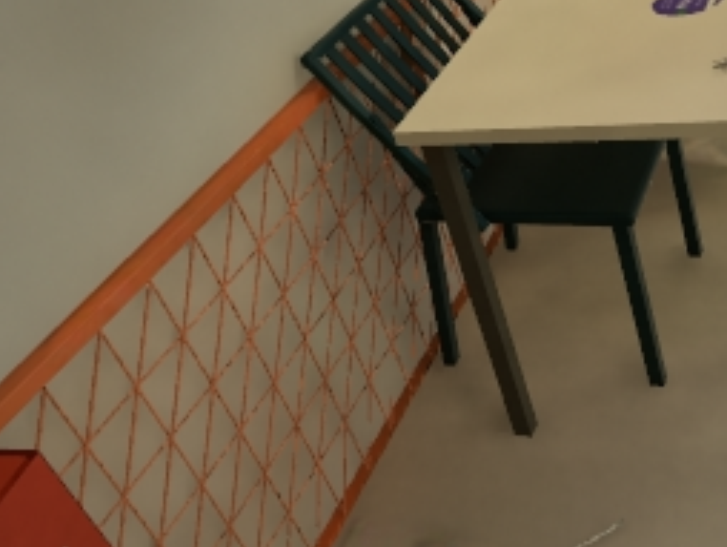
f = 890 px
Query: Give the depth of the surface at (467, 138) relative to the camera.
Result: 1.33 meters
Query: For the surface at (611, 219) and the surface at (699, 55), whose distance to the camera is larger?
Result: the surface at (611, 219)
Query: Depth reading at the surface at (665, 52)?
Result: 1.32 meters
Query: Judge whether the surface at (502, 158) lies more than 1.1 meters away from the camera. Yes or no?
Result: yes
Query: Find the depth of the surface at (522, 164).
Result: 1.78 meters
